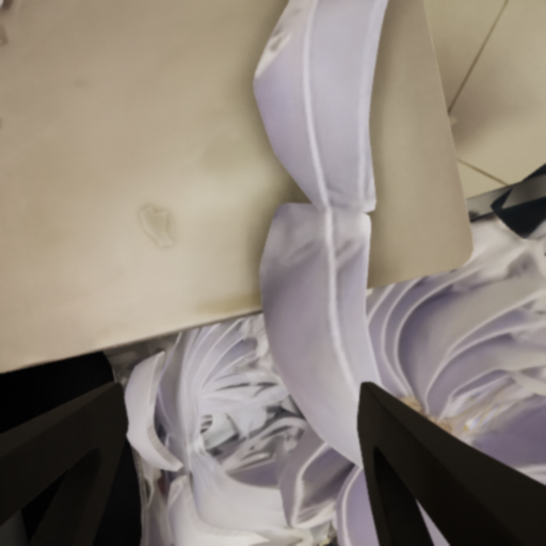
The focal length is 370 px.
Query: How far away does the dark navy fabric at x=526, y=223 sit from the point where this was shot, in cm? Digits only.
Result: 24.5
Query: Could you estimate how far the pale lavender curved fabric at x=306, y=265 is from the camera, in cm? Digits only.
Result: 13.9
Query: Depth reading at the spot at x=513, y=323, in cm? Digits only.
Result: 21.0
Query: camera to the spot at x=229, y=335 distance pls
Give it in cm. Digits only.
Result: 36.8
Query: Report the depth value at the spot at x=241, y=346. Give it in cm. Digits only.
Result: 36.3
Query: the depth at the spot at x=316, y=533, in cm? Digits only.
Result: 37.2
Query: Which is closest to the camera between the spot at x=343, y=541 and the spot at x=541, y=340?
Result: spot at x=541, y=340
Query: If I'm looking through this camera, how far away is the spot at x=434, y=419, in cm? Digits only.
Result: 25.9
